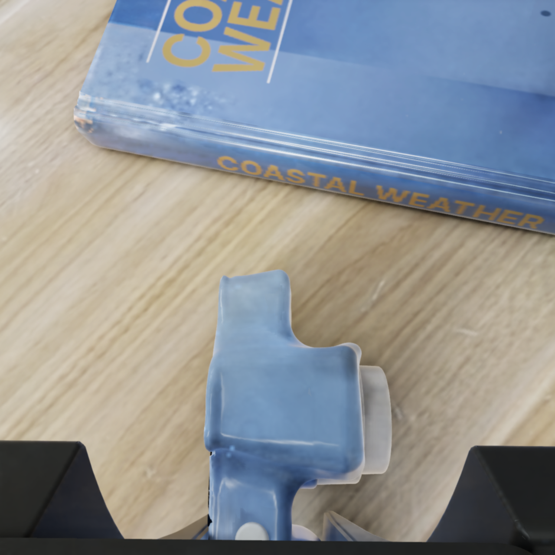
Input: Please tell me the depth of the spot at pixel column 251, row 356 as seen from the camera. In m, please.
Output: roughly 0.117 m
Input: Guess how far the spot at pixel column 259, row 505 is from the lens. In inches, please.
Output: roughly 4.6 in
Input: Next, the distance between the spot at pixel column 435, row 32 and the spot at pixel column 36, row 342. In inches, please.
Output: roughly 7.9 in
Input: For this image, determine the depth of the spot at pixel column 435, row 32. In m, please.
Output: roughly 0.208 m
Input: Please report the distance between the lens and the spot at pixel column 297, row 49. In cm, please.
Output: roughly 20.8 cm
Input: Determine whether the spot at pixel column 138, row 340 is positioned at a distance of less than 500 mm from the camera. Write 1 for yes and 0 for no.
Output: 1
